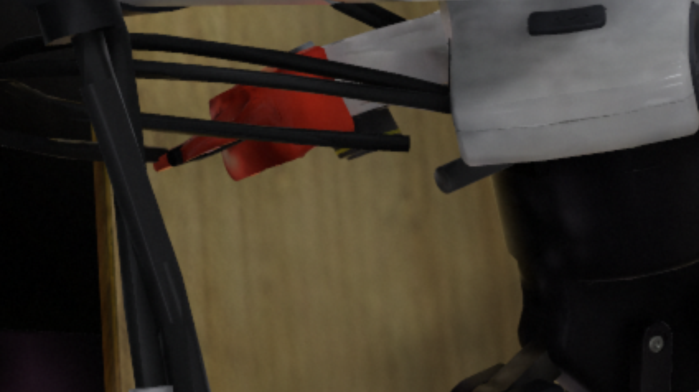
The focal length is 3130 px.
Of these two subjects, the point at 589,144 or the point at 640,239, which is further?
the point at 640,239

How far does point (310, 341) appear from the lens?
1020 mm

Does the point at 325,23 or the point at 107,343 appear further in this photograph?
the point at 325,23

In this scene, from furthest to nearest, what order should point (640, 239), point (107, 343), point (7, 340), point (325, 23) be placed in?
point (7, 340) → point (325, 23) → point (107, 343) → point (640, 239)

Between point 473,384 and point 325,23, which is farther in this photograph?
point 325,23

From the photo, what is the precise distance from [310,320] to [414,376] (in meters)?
0.039

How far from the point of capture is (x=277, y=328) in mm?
1019

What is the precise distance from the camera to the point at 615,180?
2.841ft

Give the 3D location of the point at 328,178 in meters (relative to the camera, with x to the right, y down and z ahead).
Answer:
(-0.007, -0.006, 1.052)

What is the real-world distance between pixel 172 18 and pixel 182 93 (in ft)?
0.095

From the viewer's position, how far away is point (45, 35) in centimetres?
42.3

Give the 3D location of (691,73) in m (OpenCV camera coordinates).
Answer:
(0.089, -0.032, 0.812)

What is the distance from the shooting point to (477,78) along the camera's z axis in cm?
81.8

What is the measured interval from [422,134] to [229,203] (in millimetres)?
77

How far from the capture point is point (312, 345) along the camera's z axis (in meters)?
1.020

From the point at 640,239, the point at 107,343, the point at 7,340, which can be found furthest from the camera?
the point at 7,340

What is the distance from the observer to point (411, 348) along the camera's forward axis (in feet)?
3.379

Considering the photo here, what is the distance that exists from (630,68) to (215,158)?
0.867ft

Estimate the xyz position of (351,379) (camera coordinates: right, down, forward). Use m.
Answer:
(0.001, 0.060, 1.018)

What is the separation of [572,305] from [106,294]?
7.53 inches

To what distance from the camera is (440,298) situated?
104.2 cm

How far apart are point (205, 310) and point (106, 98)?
598mm

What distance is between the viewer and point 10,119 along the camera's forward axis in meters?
1.986
